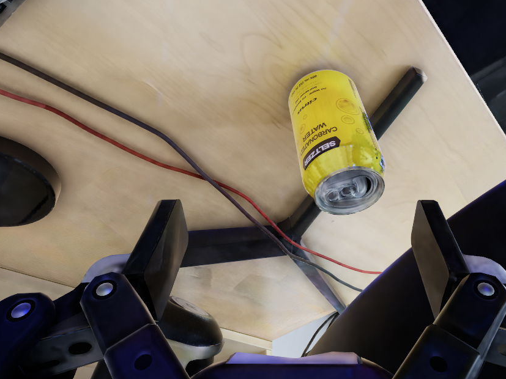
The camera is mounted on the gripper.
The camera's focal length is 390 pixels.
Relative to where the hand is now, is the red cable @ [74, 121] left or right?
left
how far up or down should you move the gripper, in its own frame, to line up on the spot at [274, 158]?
12.3 cm down
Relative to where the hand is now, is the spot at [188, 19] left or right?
left
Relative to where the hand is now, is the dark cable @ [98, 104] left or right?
left
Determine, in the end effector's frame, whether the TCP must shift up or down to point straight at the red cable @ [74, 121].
down
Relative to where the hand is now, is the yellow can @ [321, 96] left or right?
right
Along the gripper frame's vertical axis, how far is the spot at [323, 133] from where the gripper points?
3.8 cm down
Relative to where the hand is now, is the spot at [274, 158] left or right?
left
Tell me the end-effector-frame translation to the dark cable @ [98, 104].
18.0 cm left, 3.9 cm down, 19.2 cm forward
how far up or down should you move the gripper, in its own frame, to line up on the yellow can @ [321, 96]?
2.5 cm down
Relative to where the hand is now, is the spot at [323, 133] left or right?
right
